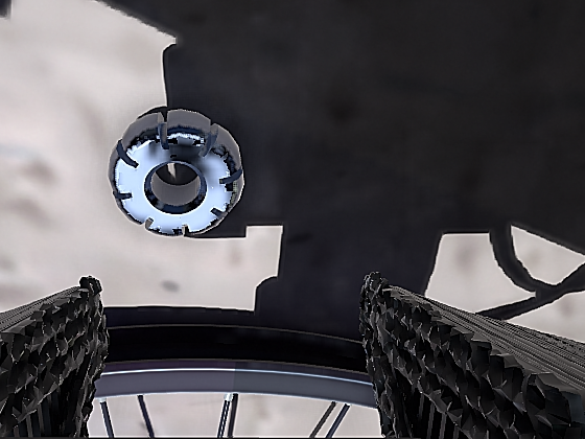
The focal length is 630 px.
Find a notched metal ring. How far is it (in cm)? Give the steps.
Position in the image: (214, 143)
Edge pixels: (109, 183), (241, 163)
Apparent size = √((241 - 109)² + (183 - 163)²) = 134 px
Physical size ≈ 3.8 cm
Distance = focal length · physical size / apparent size = 630 · 3.8 / 134 = 17.9 cm
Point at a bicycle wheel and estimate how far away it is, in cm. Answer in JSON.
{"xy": [311, 366], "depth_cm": 20.8}
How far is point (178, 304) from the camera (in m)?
0.224
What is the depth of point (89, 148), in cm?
19.1
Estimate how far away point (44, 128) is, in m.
0.187
